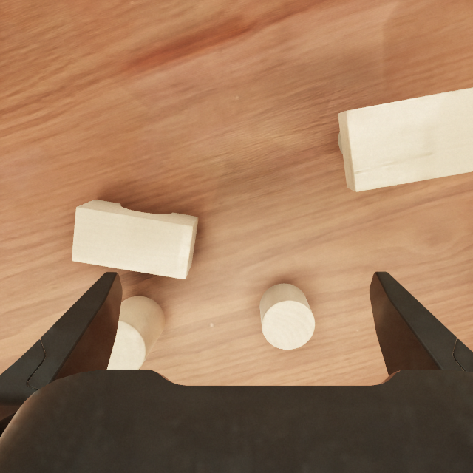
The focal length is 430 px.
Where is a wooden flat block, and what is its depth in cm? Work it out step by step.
Location: (383, 129)
Edges: (403, 100), (417, 181)
Apparent span = sqrt((417 - 403)^2 + (181 - 100)^2) = 82 px
Real span: about 2.9 cm
Depth = focal length * real span / apparent span = 430 * 2.9 / 82 = 15.2 cm
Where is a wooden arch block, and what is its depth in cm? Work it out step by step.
Location: (141, 233)
Edges: (74, 228), (193, 248)
Apparent span = sqrt((193 - 74)^2 + (248 - 228)^2) = 121 px
Real span: about 6.2 cm
Depth = focal length * real span / apparent span = 430 * 6.2 / 121 = 22.0 cm
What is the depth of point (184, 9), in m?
0.22
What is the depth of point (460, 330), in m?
0.26
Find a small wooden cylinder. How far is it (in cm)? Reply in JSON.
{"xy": [279, 327], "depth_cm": 23.0}
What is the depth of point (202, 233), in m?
0.25
